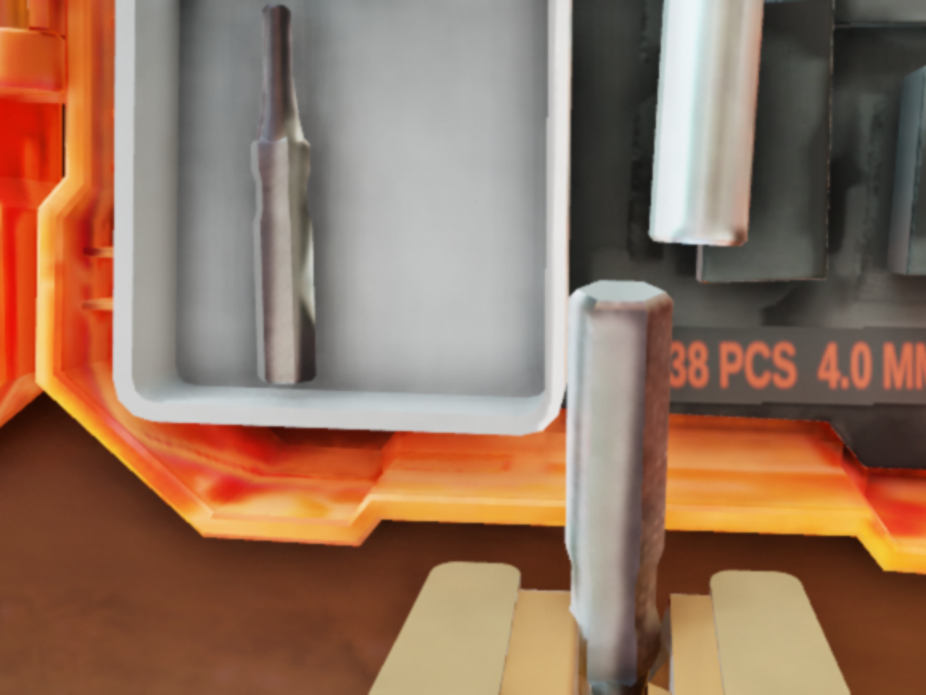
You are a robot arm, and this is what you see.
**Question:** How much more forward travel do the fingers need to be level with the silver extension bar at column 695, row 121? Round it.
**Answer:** 0.03 meters from the fingertips.

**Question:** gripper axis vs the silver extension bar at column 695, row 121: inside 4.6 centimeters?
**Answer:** Yes.

